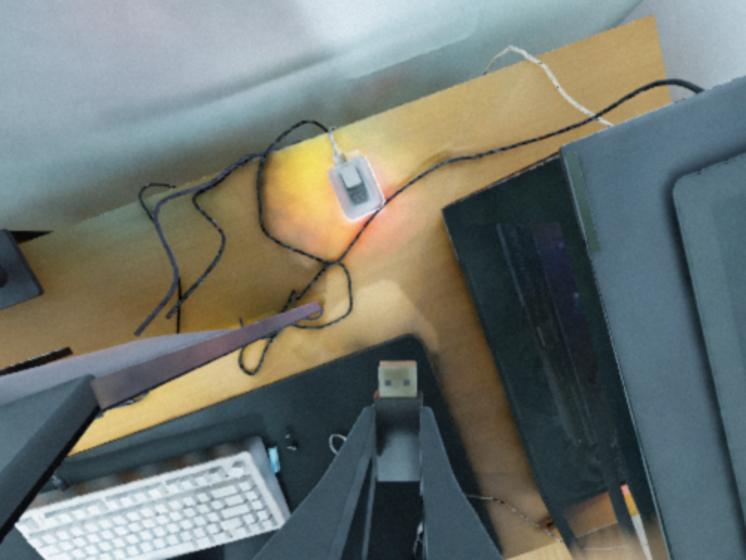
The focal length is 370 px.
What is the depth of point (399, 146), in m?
0.453
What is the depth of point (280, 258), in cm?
47.1
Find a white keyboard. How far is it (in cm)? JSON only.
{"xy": [167, 517], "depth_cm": 49.1}
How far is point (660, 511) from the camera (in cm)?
13.6
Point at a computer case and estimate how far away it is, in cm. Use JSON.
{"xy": [684, 134], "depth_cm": 11.0}
